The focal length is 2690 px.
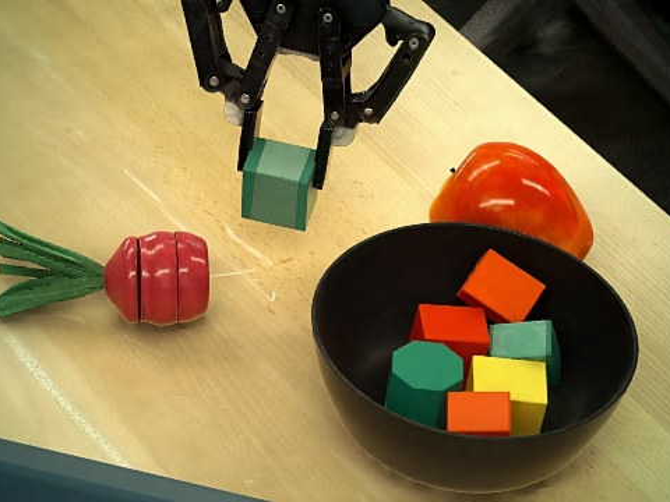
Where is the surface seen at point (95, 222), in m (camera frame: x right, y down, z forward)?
(-0.136, -0.016, 1.527)

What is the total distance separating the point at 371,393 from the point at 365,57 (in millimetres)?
317

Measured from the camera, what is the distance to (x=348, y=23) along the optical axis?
143.6 cm

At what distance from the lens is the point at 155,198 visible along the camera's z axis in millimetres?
1549

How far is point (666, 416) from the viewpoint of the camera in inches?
57.12

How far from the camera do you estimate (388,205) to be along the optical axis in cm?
156.7

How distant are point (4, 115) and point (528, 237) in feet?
1.12

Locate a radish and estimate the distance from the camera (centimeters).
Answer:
[176, 264], 143.4 centimeters

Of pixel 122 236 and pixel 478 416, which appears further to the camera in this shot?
pixel 122 236

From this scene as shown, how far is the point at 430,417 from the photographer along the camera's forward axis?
1.40 meters

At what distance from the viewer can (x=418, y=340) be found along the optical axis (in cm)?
141.4

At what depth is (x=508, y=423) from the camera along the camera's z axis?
1.37m

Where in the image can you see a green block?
[275, 201]

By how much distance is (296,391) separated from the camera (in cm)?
143.5

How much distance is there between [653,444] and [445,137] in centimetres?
27.7

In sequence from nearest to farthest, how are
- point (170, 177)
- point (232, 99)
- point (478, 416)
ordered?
point (478, 416) < point (232, 99) < point (170, 177)

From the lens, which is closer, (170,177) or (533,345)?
(533,345)

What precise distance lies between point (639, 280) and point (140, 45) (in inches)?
13.87

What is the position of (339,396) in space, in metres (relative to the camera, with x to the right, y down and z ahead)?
(0.002, 0.074, 1.360)

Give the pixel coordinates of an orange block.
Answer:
(515, 299)
